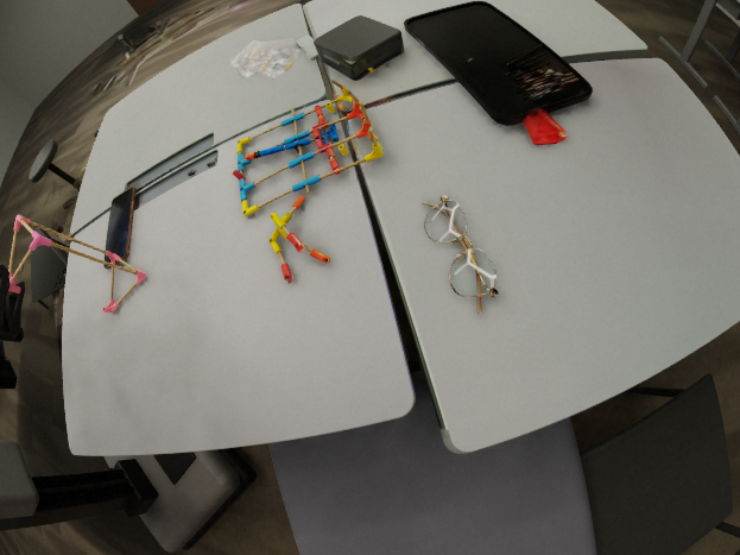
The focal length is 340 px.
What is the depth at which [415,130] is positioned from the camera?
0.46 m

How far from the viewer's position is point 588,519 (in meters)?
0.40

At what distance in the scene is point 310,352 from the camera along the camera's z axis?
39.5 centimetres

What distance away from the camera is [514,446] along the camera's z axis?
469mm

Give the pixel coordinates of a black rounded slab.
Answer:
(484, 70)

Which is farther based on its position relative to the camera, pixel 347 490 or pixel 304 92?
pixel 304 92

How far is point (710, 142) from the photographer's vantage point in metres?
0.35

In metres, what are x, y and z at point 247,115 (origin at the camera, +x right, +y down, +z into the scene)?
(-0.225, -0.298, 0.555)

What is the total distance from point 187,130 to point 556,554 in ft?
3.48

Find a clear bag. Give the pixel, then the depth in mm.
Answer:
(269, 64), 586 mm

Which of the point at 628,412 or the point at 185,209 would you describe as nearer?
the point at 185,209

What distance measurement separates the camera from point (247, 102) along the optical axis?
56.9cm

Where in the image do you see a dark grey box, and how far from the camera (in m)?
(339, 51), 0.489 m

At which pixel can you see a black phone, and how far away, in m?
[125,212], 0.546 m

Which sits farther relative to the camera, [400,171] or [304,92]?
[304,92]

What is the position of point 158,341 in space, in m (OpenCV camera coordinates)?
(-0.323, 0.098, 0.448)

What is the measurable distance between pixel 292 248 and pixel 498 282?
0.860 feet

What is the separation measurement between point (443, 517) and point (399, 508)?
75 mm

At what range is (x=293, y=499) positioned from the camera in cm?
51.2

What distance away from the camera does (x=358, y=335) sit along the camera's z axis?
0.39m

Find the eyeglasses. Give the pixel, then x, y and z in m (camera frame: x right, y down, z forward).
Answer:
(469, 278), at (0.111, 0.001, 0.370)

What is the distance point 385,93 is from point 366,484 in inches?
25.37
